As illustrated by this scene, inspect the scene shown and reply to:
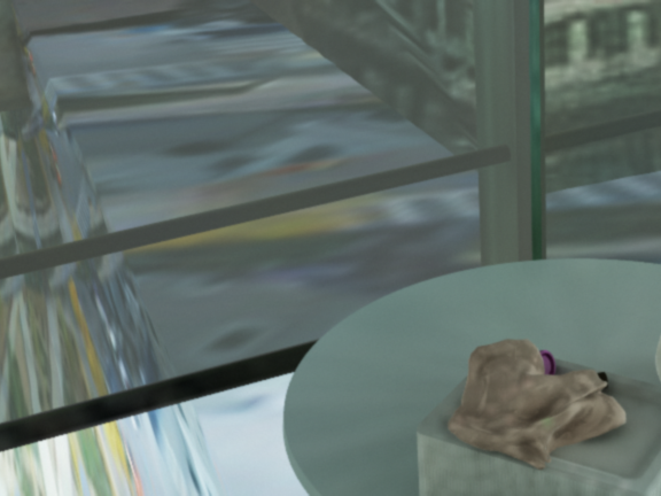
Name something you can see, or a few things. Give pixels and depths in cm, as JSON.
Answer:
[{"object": "beige cloth", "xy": [522, 401], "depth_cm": 172.3}]

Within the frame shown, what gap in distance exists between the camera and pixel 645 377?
216.0 centimetres

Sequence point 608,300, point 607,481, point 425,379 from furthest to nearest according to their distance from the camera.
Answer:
1. point 608,300
2. point 425,379
3. point 607,481

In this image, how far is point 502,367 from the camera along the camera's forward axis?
5.833 ft

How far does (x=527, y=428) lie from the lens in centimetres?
169.1

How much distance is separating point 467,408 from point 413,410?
37.4 cm

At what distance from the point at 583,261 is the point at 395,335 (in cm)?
46.9

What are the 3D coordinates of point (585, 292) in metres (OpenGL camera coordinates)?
(0.493, -0.085, -2.456)

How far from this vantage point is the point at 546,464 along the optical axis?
1.675 meters

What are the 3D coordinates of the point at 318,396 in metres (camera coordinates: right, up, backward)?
(-0.021, -0.254, -2.190)

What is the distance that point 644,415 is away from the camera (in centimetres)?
177.8

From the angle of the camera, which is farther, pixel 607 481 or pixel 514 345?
pixel 514 345

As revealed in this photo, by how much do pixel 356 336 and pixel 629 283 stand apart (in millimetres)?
553

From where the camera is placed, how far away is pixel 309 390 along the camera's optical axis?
2210 mm

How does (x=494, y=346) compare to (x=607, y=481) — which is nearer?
(x=607, y=481)

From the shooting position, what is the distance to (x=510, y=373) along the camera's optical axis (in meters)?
1.759

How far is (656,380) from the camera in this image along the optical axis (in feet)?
7.044

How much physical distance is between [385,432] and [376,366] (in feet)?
0.691
